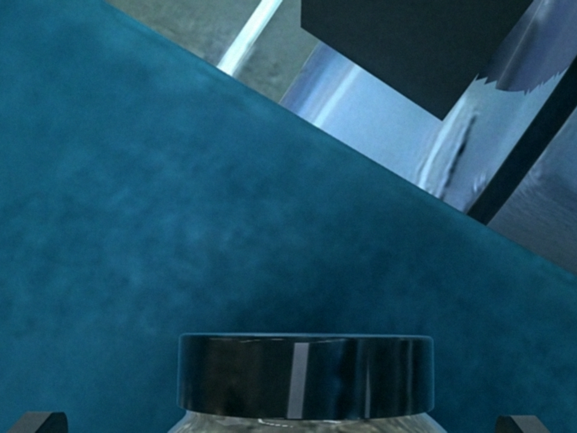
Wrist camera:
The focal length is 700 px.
measured depth of the surface at (182, 336) (m):
0.17
the surface at (516, 275) depth estimate (m):
0.21
range to the surface at (419, 264) (m):
0.21
3D dist the surface at (182, 336) to the surface at (516, 275) (m):
0.11
the surface at (190, 273) depth (m):
0.22
the surface at (19, 395) camera distance (m):
0.21
